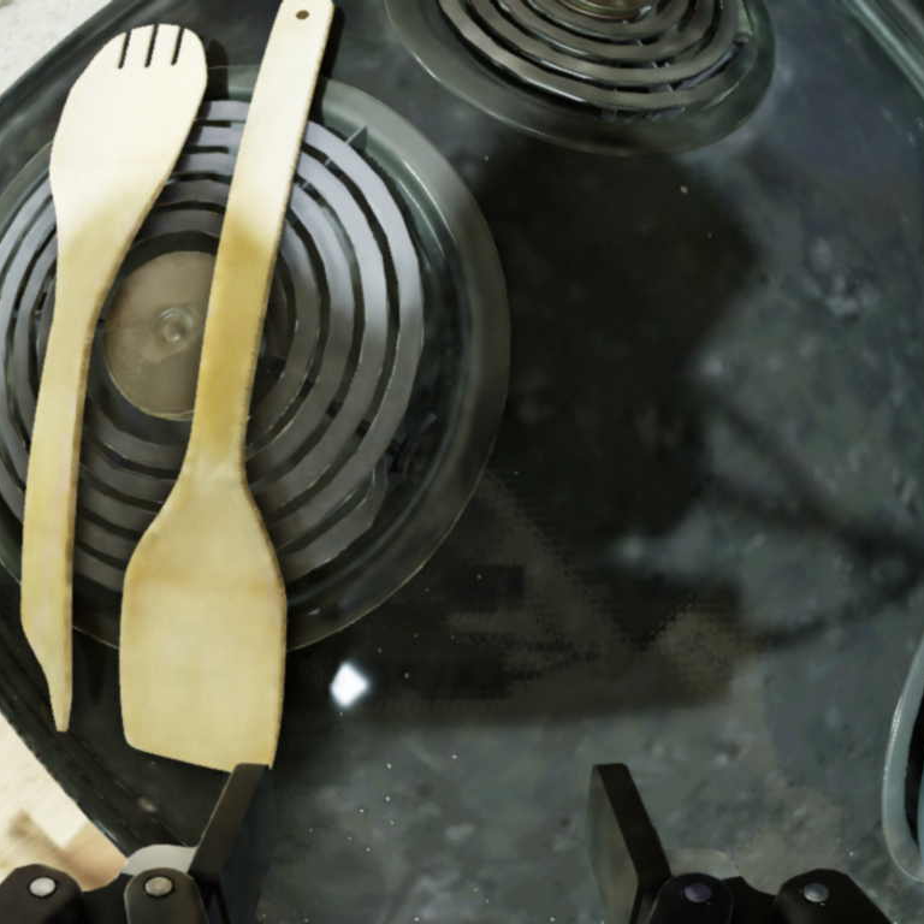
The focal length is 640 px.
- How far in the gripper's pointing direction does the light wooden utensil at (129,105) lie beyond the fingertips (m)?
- I'd say 0.102m.
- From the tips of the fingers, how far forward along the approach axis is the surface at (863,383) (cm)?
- 11.9cm in the pointing direction.
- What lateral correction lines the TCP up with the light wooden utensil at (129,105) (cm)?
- I'd say 12.1cm left.
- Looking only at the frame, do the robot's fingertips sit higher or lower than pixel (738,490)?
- The robot's fingertips are lower in the frame.
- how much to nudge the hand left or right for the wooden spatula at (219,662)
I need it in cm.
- 7.4cm left to line up with the wooden spatula at (219,662).
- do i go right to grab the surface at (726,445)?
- yes
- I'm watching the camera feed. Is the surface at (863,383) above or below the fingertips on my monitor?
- The surface at (863,383) appears above the fingertips in the photo.
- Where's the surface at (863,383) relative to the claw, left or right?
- For the surface at (863,383), it's right.
